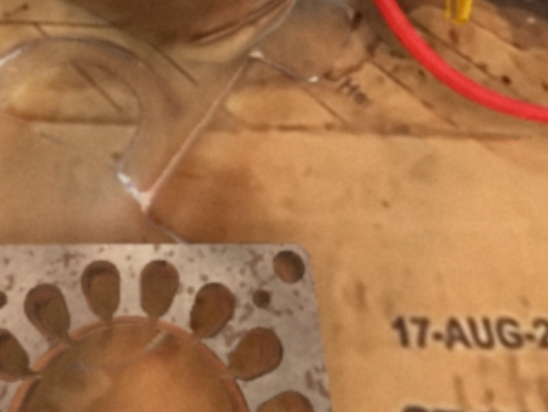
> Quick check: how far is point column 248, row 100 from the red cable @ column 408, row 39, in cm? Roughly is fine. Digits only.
4
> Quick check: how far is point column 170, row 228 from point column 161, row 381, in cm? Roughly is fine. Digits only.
3
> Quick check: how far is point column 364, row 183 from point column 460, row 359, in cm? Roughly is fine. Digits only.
4
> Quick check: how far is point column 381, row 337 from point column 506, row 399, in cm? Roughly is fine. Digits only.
3
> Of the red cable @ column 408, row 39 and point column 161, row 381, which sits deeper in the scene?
red cable @ column 408, row 39
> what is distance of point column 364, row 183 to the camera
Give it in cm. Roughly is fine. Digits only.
14
